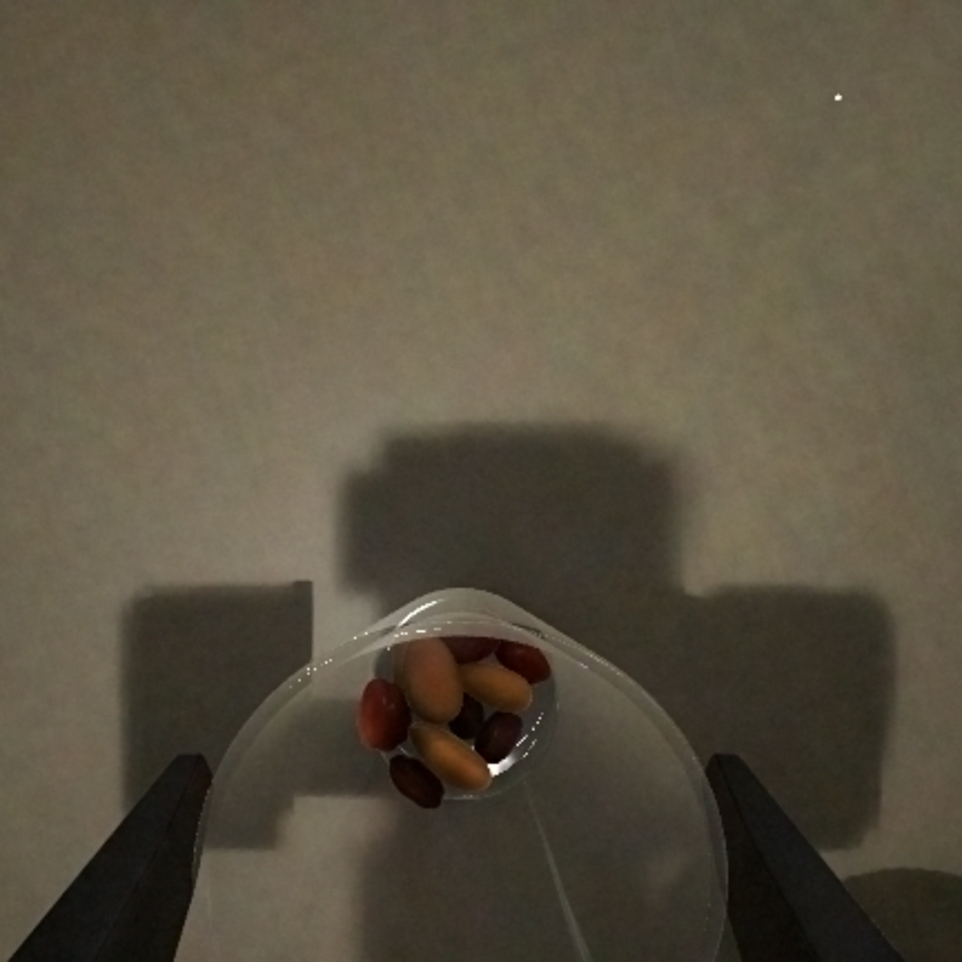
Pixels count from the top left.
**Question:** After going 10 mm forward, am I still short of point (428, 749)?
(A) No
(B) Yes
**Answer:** B

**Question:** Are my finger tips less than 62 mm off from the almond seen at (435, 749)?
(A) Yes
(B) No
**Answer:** A

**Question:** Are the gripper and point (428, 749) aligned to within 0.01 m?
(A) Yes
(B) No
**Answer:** B

